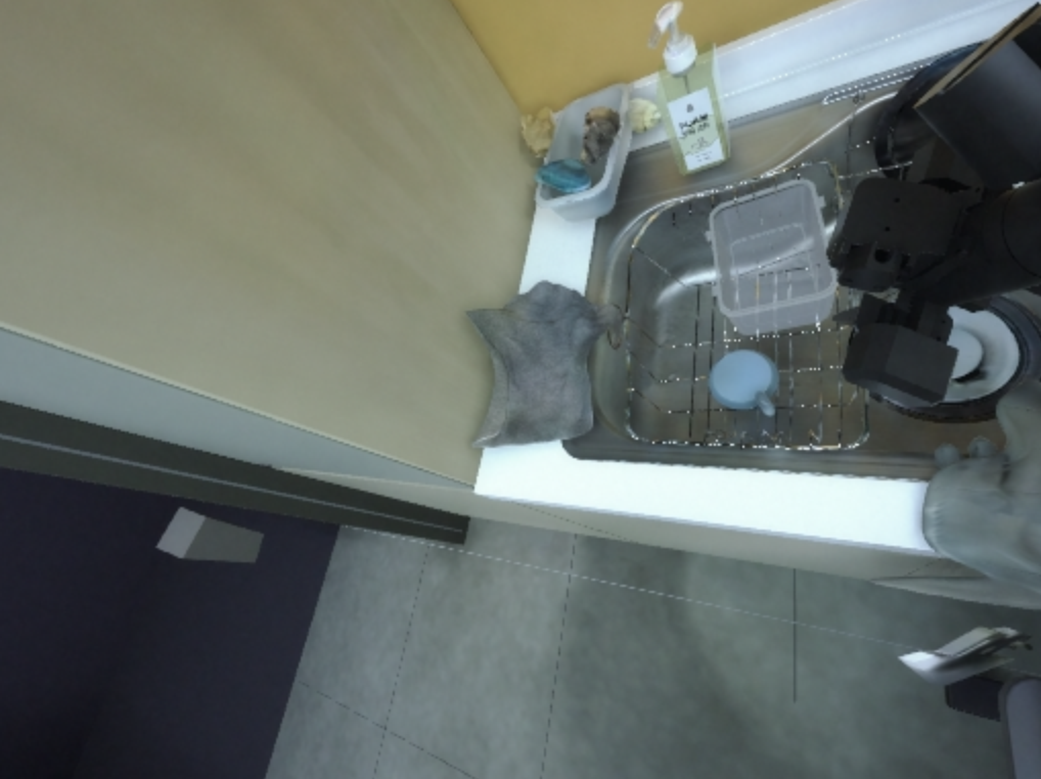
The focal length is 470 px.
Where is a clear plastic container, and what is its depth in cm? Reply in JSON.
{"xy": [794, 313], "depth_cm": 55.8}
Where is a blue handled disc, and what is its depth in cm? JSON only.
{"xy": [741, 371], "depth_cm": 60.1}
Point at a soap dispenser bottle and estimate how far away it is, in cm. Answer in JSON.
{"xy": [692, 82], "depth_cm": 53.6}
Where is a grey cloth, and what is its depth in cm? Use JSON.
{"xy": [549, 360], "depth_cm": 64.7}
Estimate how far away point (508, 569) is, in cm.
153.4
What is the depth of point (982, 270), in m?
0.27
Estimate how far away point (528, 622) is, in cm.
143.2
